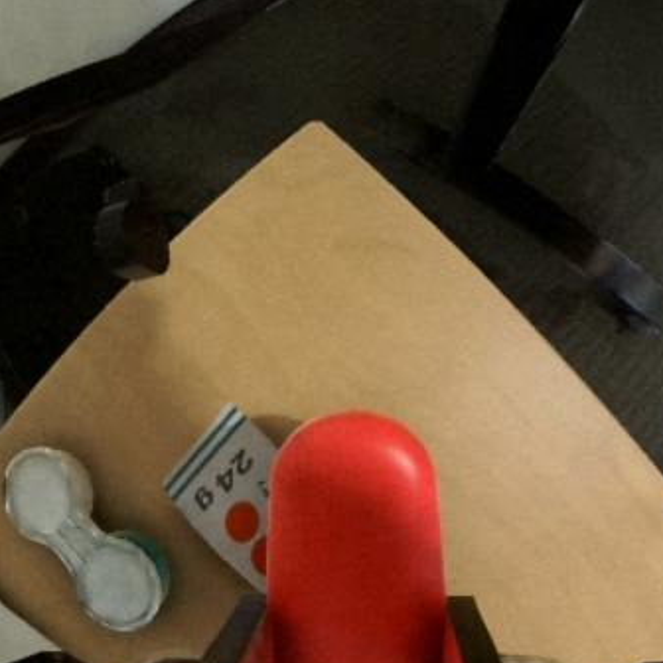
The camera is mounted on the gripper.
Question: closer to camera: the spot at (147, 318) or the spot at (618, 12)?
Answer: The spot at (147, 318)

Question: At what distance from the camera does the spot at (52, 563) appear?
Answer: Approx. 15.2 cm

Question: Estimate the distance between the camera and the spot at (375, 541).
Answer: Approx. 9.3 cm

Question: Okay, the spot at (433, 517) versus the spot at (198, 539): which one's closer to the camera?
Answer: The spot at (433, 517)

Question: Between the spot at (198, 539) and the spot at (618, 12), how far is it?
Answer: Approx. 151.0 cm

